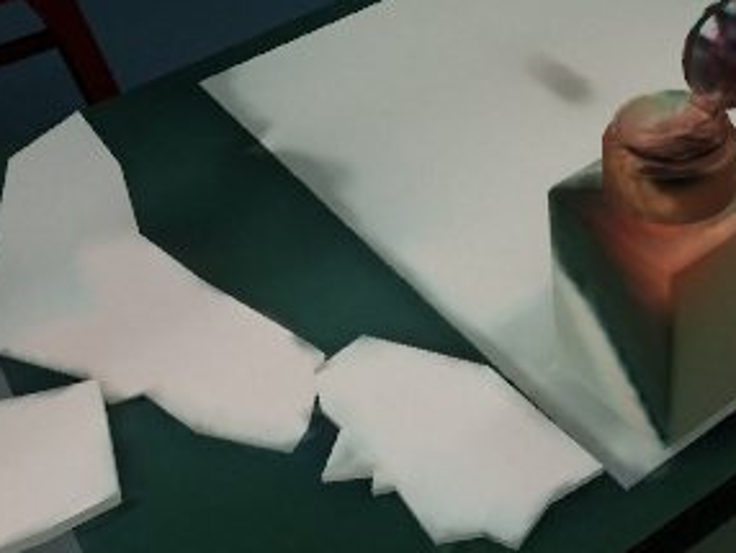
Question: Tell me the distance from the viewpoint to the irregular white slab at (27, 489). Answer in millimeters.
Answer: around 409 millimeters

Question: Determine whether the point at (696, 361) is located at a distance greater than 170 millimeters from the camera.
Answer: yes

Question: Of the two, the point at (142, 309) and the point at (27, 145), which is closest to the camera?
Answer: the point at (142, 309)

